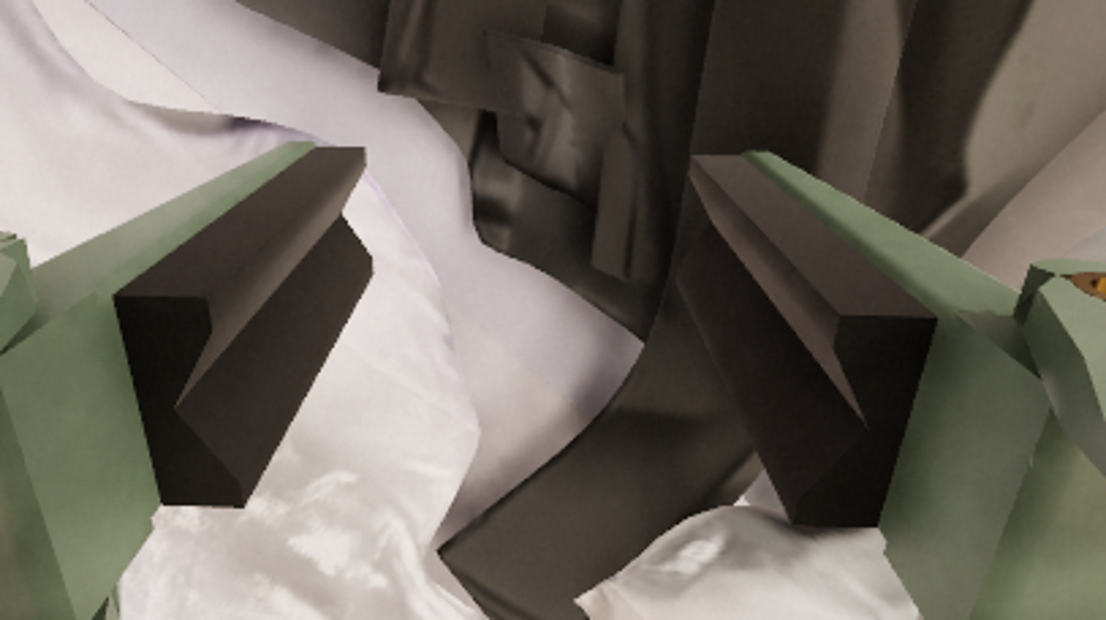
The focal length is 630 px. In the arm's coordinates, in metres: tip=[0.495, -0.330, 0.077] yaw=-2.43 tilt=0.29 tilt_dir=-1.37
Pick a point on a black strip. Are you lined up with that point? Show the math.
Black strip: at (536, 80)
Spot straight below the gripper: (493, 188)
Offset right in the image: about 0.007 m
Offset up in the image: about 0.025 m
Image right, in the arm's axes = (cos(yaw), sin(yaw)) = (cos(-2.43), sin(-2.43)) = (-0.757, -0.653)
Image up, in the arm's axes = (-sin(yaw), cos(yaw)) = (0.653, -0.757)
Move = offset right * image right + offset up * image up = 0.007 * (-0.757, -0.653) + 0.025 * (0.653, -0.757) = (0.011, -0.023) m
Target = tip + move = (0.495, -0.330) + (0.011, -0.023) = (0.506, -0.353) m
Length of the move = sqrt(0.011^2 + (-0.023)^2) = 0.025 m
Lined up (within 0.02 m)? 0.025 >= 0.02, so no
